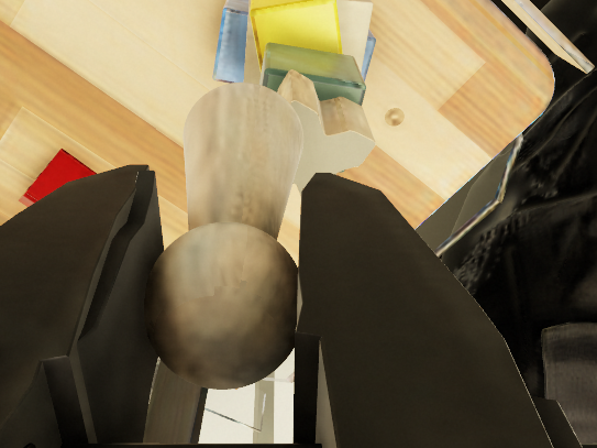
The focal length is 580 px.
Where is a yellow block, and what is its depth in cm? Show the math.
Position in the image: (294, 20)
Endpoints: (252, 33), (338, 17)
Size in the image = √((338 - 252)² + (33 - 17)²) = 87 px
Actual size ≈ 2.8 cm
Depth = focal length × actual size / size in the image = 580 × 2.8 / 87 = 18.7 cm
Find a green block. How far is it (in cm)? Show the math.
Position in the image: (280, 59)
Endpoints: (262, 66), (364, 83)
Size in the image = √((364 - 262)² + (83 - 66)²) = 103 px
Actual size ≈ 2.9 cm
Depth = focal length × actual size / size in the image = 580 × 2.9 / 103 = 16.3 cm
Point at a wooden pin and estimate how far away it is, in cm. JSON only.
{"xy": [244, 329], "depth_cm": 6.2}
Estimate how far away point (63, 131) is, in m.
0.28
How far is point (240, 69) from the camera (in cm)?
23.2
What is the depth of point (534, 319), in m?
0.37
